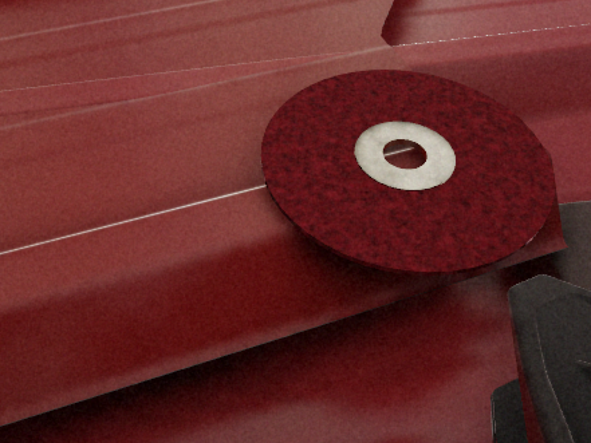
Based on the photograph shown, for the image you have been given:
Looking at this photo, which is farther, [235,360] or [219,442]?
[235,360]

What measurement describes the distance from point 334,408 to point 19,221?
0.14 metres

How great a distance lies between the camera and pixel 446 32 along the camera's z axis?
0.37 m

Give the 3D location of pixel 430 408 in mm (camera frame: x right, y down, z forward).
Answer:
(49, 68, 205)

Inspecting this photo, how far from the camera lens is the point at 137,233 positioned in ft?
0.61

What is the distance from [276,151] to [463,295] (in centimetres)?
10.0

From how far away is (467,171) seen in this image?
0.680 ft

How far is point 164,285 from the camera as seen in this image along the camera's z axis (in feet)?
0.59

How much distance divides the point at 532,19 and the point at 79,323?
13.60 inches

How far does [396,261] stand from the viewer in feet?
0.59

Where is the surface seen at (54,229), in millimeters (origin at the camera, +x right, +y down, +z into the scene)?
(-94, 3, 217)

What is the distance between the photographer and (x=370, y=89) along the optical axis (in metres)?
0.24

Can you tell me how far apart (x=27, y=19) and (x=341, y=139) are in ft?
0.68

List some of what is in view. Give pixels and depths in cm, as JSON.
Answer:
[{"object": "cutting disc", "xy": [406, 213], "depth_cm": 19.3}]

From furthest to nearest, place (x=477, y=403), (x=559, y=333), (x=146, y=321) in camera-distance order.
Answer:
(x=477, y=403)
(x=146, y=321)
(x=559, y=333)

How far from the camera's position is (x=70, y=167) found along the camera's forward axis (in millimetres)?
239

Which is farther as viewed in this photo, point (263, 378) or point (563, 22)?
point (563, 22)

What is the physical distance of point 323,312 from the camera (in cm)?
19.6
